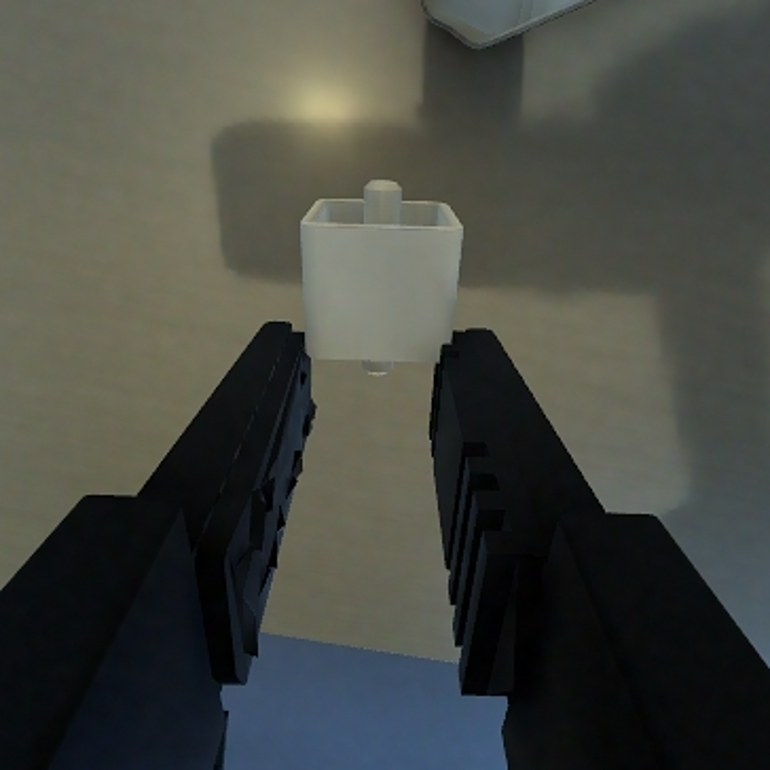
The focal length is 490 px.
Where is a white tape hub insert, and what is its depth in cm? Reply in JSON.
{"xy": [409, 288], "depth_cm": 5.7}
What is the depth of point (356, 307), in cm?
5.8
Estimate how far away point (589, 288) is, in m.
0.182
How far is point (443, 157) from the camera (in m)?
0.162
